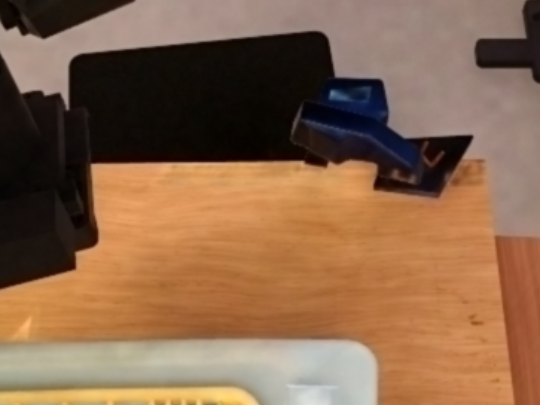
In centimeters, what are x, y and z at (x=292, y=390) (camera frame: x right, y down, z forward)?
(1.3, 10.3, 45.7)

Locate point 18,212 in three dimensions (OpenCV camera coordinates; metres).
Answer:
(-0.102, 0.004, 0.350)

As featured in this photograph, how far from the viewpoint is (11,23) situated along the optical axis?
14.80 inches

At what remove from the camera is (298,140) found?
0.585 m

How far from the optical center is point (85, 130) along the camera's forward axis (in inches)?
18.37

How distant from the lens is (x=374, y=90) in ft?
1.877

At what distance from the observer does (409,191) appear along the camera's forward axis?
0.606m

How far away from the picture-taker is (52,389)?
0.477 m

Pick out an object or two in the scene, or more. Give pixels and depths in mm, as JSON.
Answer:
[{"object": "blue clamp", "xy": [359, 127], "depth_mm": 554}]

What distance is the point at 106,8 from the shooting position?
0.386 meters

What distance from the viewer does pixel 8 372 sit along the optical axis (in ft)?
1.582

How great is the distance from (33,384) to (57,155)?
0.140 metres
